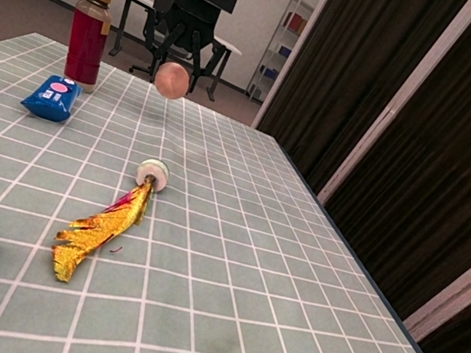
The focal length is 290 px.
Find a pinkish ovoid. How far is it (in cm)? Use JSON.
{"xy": [169, 78], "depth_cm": 48.9}
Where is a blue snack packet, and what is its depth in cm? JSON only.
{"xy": [50, 99], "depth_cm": 39.3}
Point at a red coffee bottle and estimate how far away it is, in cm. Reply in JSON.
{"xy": [86, 15], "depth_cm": 46.4}
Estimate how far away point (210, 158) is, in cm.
56.0
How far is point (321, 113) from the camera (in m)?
0.992
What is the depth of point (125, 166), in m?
0.401
